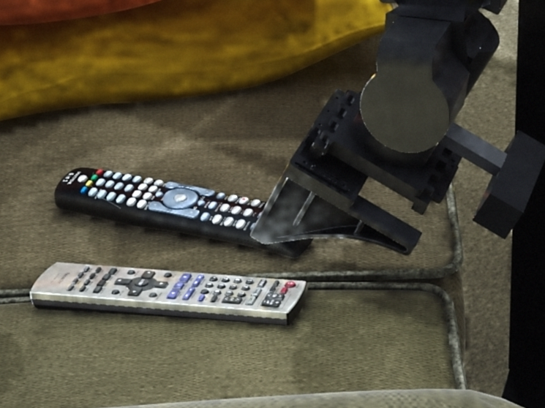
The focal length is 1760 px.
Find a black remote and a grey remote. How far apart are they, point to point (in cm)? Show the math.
Black remote: pixel (194, 213), depth ~ 129.8 cm
Grey remote: pixel (66, 286), depth ~ 123.7 cm
Difference in the image plane ~ 10.1 cm
Depth difference = 129.8 - 123.7 = 6.1 cm
Total distance = sqrt(difference in the image plane**2 + depth difference**2) = sqrt(10.1**2 + 6.1**2) = 11.8 cm
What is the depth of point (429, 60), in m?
1.051
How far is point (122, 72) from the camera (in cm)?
144.9
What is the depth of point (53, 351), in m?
1.186
